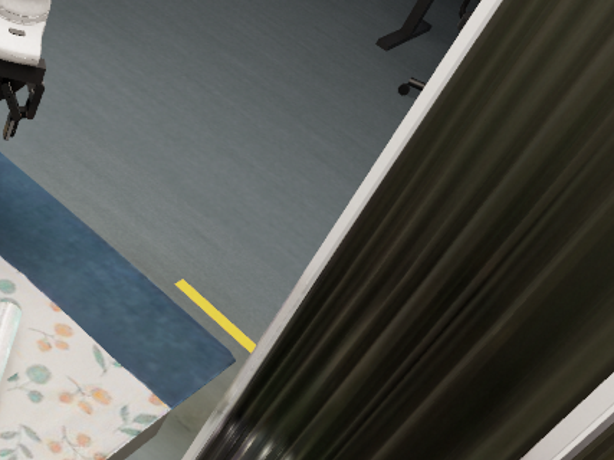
Quick sanity check: pixel column 23, row 278 more than 80 cm out from the camera? Yes or no? -> Yes.
Of pixel column 371, row 275 and pixel column 476, row 358, which lies nearer to the camera? -> pixel column 476, row 358
Estimate how far pixel column 108, row 381 lies from pixel column 577, row 265 in the physical scene. Measure in cm. Just the number. -> 61.6
Estimate how far pixel column 581, row 324 lies from pixel column 561, row 207 in the physical scene. Measure in cm. Just the number. -> 14.7
